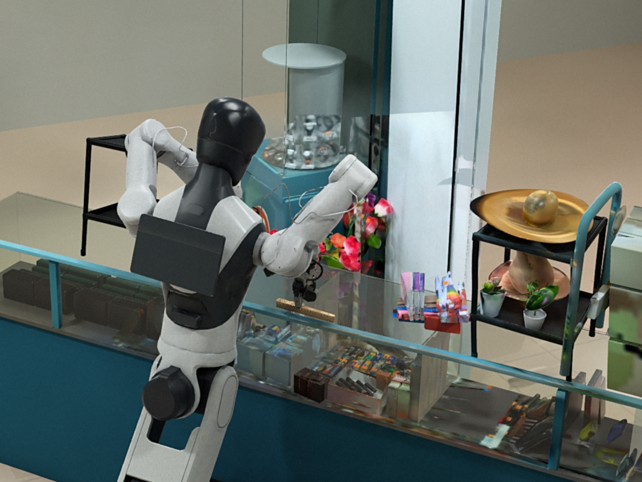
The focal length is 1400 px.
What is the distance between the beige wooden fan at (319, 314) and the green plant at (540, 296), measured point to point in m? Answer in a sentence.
The beige wooden fan at (319, 314) and the green plant at (540, 296) sit about 0.72 meters from each other.

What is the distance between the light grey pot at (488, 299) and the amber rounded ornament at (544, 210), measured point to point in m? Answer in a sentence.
The light grey pot at (488, 299) and the amber rounded ornament at (544, 210) sit about 0.30 meters from each other.

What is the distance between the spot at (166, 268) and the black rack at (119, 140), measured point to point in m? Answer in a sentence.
The spot at (166, 268) and the black rack at (119, 140) sit about 0.80 meters from each other.

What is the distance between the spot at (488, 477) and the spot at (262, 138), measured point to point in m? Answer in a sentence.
The spot at (488, 477) and the spot at (262, 138) sit about 1.22 meters from each other.

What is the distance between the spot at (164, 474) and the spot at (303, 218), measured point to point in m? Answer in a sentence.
The spot at (164, 474) and the spot at (303, 218) sit about 0.86 meters from each other.

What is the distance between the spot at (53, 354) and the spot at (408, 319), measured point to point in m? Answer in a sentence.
The spot at (53, 354) and the spot at (408, 319) sit about 1.34 meters from each other.

